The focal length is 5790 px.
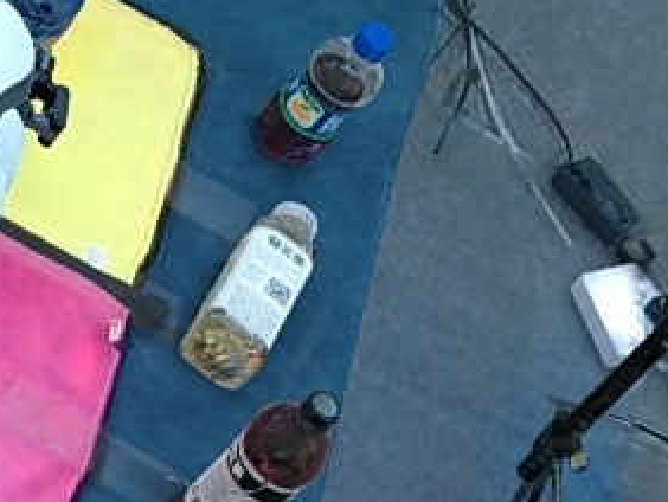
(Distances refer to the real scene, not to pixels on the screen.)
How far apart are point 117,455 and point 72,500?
7.4 centimetres

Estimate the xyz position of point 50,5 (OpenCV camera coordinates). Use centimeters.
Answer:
(-22.1, -19.1, 451.3)

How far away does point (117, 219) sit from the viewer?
4.66 meters

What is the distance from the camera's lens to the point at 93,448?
177.57 inches

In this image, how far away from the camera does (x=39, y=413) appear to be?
450.1cm

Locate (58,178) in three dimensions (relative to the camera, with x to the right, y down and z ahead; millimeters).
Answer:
(-222, -58, 4655)

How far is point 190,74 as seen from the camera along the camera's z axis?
4.80 m

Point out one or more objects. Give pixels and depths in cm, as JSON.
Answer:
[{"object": "power supply", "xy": [586, 195], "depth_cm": 613.5}, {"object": "dark drink bottle", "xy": [304, 131], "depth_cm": 477.5}]

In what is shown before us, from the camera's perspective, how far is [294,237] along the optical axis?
4680mm

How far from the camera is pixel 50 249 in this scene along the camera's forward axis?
181.35 inches

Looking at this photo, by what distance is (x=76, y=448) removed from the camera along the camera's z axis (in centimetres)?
450.1

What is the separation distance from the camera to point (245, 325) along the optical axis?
15.066 ft
